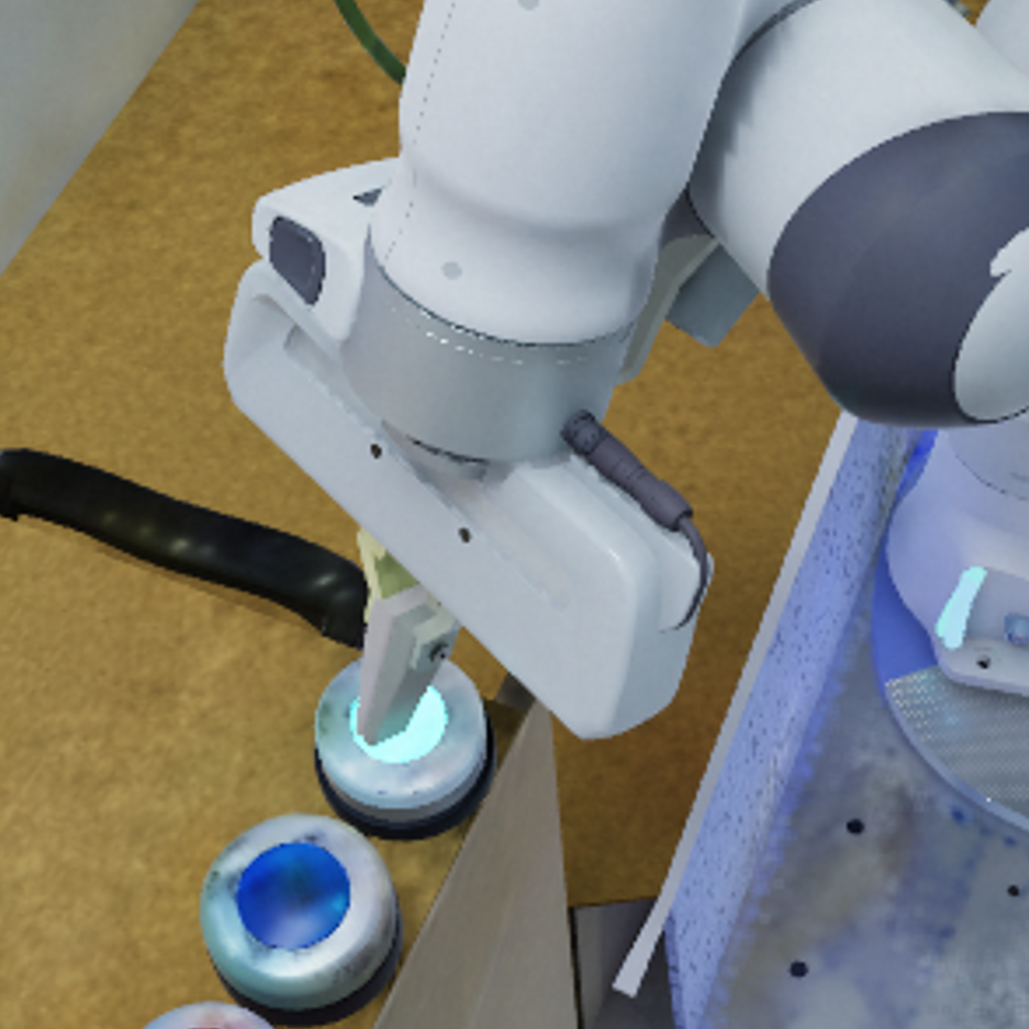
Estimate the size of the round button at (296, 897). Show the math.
True size: about 4.0 cm
Endpoints: (238, 897), (350, 897)
Apparent size = 350 - 238 = 112 px
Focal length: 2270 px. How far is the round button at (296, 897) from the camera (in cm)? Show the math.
Distance from the camera = focal length * true size / apparent size = 2270 * 4.0 / 112 = 81.1 cm
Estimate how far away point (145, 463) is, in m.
1.23
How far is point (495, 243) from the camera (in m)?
0.64
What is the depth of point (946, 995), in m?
1.24
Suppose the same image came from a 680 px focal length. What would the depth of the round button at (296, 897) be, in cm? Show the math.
Distance from the camera = focal length * true size / apparent size = 680 * 4.0 / 112 = 24.3 cm
